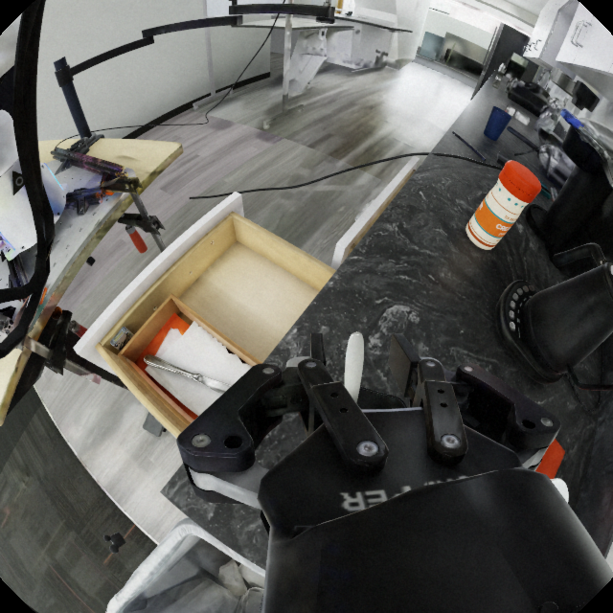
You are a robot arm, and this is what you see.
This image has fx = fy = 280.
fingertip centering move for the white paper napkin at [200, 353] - left: 223 millimetres, down: 147 millimetres
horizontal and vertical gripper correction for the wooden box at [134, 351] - left: 343 millimetres, down: 133 millimetres
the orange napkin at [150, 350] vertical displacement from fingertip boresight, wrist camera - down: 142 millimetres
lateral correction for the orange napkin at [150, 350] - left
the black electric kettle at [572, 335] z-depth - 264 millimetres
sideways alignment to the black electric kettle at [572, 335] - right: 333 millimetres
